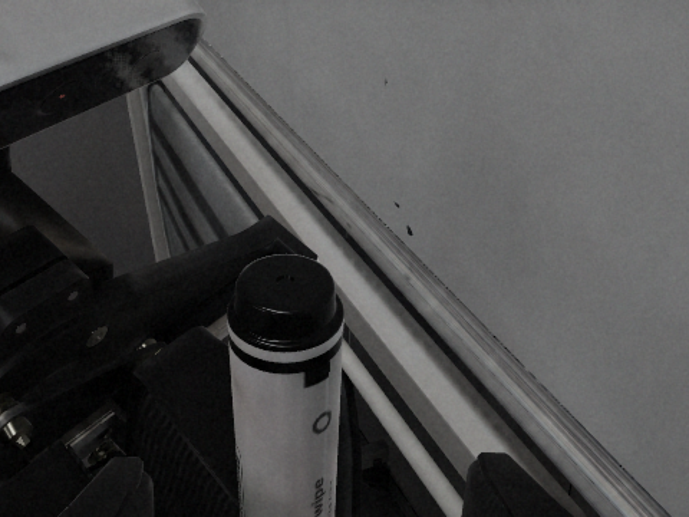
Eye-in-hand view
> in gripper-cam coordinates, is the spot at <398, 13> an up move or a down move?
up
> Teleop check — nudging the hand 10 centimetres forward, would it still be short of the spot at <398, 13>?
yes
> Distance, please: fingertips to the spot at <10, 318>. Round it. Write numbers in words.
six centimetres
